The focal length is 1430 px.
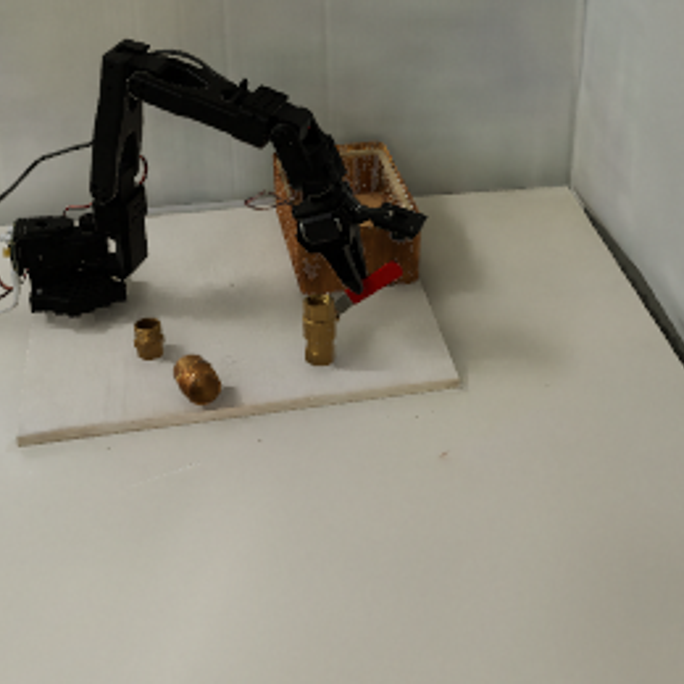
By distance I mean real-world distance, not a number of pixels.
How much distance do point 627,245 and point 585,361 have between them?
0.204 meters

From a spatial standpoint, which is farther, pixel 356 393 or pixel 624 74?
pixel 624 74

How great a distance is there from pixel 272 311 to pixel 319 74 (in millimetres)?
295

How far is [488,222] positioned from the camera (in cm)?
154.1

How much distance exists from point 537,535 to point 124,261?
486 mm

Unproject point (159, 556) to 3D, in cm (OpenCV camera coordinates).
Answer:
(-13.7, 16.0, 109.3)

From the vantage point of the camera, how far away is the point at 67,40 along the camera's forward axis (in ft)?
4.827

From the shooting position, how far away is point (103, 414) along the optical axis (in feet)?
4.059

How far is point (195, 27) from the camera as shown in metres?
1.476

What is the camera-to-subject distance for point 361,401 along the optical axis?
1.258 m

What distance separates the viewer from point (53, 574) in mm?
1080

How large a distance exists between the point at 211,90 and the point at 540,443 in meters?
0.414

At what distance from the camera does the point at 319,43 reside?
149.7cm

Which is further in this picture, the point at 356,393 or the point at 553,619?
the point at 356,393

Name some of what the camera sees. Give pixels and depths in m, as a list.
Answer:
- brass ball valve (324, 317): 1.262 m

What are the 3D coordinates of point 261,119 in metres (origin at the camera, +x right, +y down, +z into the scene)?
(-0.068, -0.190, 1.211)

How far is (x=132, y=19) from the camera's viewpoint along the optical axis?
1466mm
